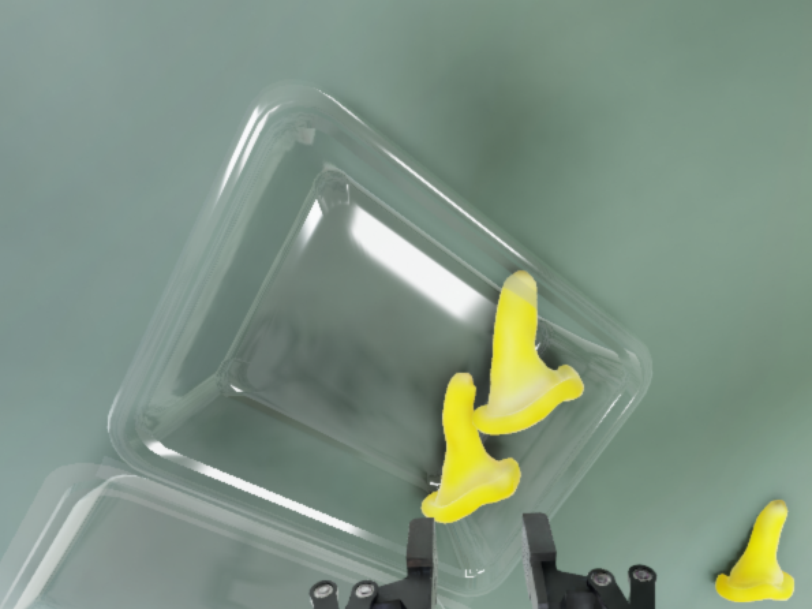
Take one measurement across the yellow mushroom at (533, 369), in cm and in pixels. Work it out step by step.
Physical span ~ 3.6 cm
Edge pixels: (492, 360), (581, 380)
Apparent span = sqrt((581 - 492)**2 + (380 - 360)**2) = 91 px
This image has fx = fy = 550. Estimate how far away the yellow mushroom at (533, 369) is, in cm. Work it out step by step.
Distance from the camera = focal length * physical span / apparent span = 550 * 3.6 / 91 = 21.8 cm
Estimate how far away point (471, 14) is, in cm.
17.9
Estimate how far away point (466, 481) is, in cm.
23.2
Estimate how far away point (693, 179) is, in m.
0.222
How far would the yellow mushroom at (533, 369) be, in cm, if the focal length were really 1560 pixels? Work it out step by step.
Distance from the camera = focal length * physical span / apparent span = 1560 * 3.6 / 91 = 61.7 cm
